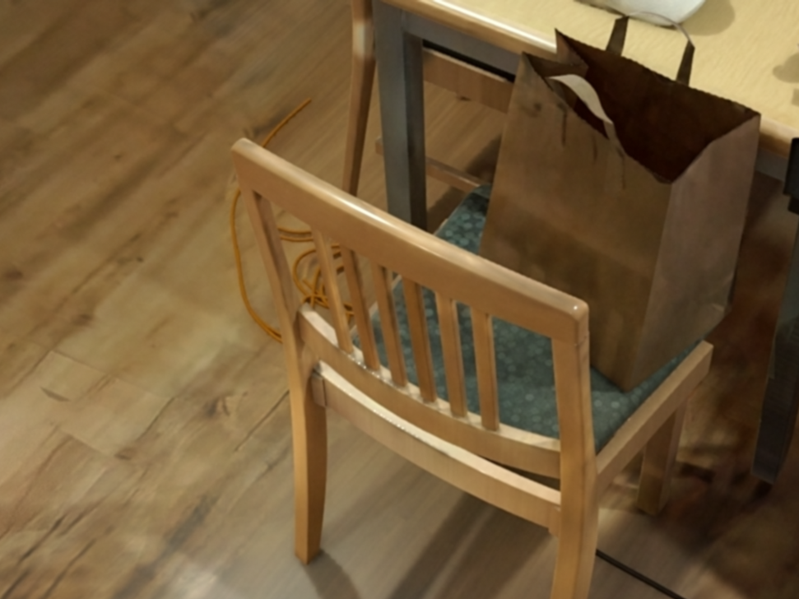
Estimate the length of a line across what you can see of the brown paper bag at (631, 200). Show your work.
Physical size ≈ 33.3 cm
Edge pixels: (495, 173), (745, 224)
Size in pixels = sqrt((745 - 495)^2 + (224 - 173)^2) = 255 px
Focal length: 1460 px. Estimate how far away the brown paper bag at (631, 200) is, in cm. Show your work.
Distance = focal length * physical size / size in pixels = 1460 * 33.3 / 255 = 190.7 cm
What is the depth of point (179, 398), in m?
2.55
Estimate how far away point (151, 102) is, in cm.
306.8
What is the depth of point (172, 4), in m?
3.29
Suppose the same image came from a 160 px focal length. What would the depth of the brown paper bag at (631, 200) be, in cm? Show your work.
Distance = focal length * physical size / size in pixels = 160 * 33.3 / 255 = 20.9 cm
